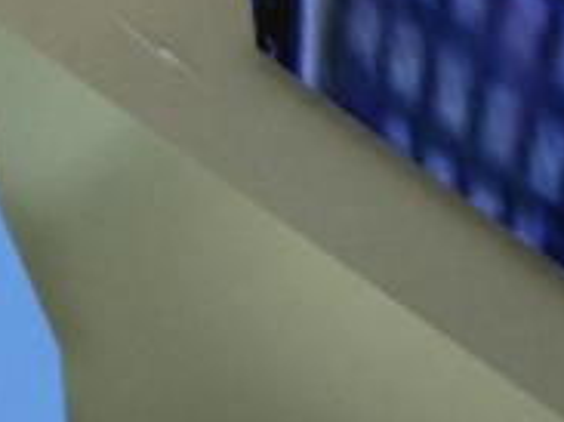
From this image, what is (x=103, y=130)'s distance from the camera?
7.61 inches

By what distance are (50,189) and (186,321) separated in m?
0.027

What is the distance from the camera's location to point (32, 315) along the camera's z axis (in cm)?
12.9

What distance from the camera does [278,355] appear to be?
17.3 centimetres

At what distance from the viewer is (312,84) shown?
20.19 inches

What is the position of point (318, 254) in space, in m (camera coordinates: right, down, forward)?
(0.005, 0.005, 0.183)

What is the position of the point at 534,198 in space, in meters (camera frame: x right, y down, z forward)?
(0.077, -0.003, 0.461)

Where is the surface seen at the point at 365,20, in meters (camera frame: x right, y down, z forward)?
(0.025, -0.059, 0.467)

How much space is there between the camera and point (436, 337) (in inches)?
6.95

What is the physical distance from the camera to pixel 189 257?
181mm

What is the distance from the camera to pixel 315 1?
480 mm

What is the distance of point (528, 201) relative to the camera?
0.465 meters

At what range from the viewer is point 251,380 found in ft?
0.561
